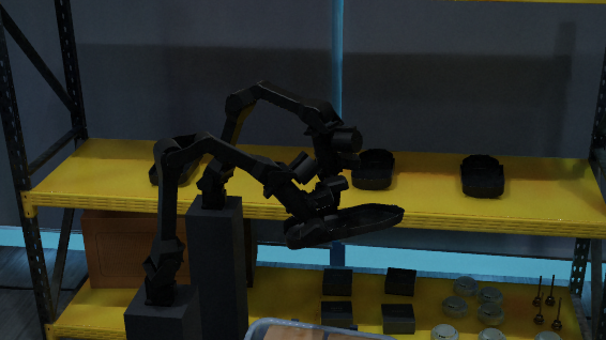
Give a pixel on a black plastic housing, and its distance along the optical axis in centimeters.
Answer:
(354, 221), 201.4 centimeters

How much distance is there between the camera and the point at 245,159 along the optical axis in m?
1.76

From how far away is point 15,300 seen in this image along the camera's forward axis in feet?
10.85

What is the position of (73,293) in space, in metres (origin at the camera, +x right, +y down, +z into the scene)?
(-0.899, 0.484, 2.984)

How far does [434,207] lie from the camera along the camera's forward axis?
7.797 ft

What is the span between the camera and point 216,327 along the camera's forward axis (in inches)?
93.45

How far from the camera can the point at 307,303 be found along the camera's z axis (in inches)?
112.36

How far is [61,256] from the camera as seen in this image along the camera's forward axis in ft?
9.30

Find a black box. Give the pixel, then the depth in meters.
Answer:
(398, 284), 2.872 meters

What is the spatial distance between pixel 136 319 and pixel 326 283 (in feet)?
3.94

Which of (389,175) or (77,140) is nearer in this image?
(389,175)

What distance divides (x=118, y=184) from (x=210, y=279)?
1.700ft

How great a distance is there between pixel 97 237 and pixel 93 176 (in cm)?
33.8

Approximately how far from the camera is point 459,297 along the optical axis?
279.6cm

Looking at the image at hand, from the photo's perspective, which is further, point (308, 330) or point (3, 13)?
point (3, 13)

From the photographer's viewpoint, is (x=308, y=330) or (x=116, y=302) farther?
(x=116, y=302)

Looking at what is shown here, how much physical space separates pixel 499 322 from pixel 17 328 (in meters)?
1.92

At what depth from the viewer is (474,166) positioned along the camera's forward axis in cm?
264.7

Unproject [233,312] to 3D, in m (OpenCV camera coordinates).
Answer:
(-0.212, 0.440, 2.341)
